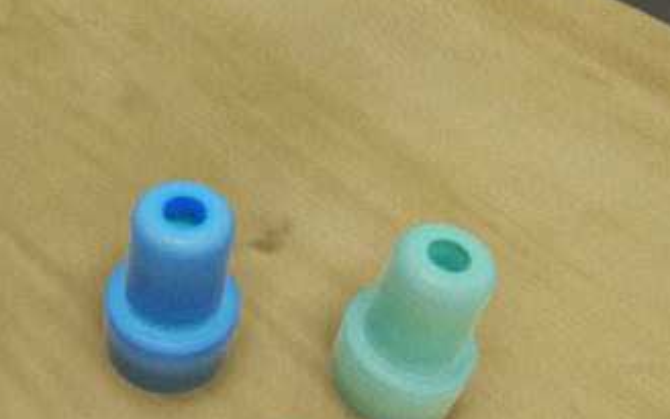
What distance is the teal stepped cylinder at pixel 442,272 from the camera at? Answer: 5.3 inches
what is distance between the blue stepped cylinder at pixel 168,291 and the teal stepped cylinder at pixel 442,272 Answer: 1.8 inches
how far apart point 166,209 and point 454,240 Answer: 2.0 inches
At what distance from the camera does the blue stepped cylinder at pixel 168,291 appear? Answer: 5.2 inches
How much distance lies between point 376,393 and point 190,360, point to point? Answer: 1.4 inches
